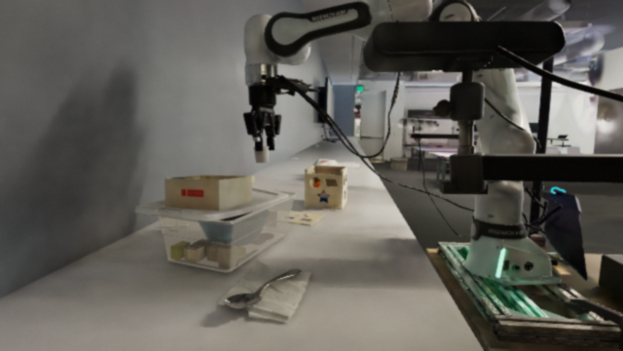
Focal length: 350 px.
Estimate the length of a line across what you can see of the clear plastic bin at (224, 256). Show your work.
True span ≈ 30.8 cm
Opposite edges: (166, 248), (287, 225)
Apparent span = √((287 - 166)² + (248 - 225)²) = 123 px
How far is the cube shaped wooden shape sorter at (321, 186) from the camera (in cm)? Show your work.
True span ≈ 16.6 cm
Opposite edges: (304, 186), (347, 188)
Apparent span = √((347 - 304)² + (188 - 186)²) = 43 px
Depth = focal length · true span / apparent span = 350 · 16.6 / 43 = 135.1 cm
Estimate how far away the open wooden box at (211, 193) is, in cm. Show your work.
True span ≈ 18.3 cm
Opposite edges: (164, 193), (252, 193)
Apparent span = 252 - 164 = 88 px
Depth = focal length · true span / apparent span = 350 · 18.3 / 88 = 72.8 cm
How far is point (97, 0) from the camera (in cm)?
77.7
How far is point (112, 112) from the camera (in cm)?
83.8
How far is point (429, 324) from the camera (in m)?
0.529
